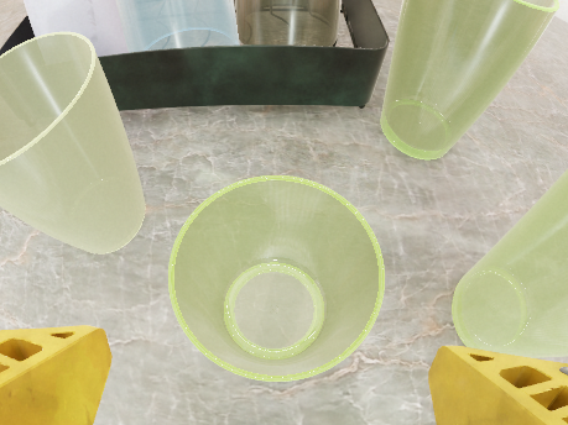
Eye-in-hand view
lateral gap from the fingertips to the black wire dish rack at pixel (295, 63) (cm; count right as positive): 0.9
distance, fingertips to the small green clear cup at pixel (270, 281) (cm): 9.8
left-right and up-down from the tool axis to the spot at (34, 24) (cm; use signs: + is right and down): [-17.9, -12.8]
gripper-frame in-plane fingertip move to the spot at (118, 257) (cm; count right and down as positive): [-9.7, 2.8]
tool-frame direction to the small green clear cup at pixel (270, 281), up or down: down
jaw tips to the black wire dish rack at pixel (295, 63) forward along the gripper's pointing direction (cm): 14.0
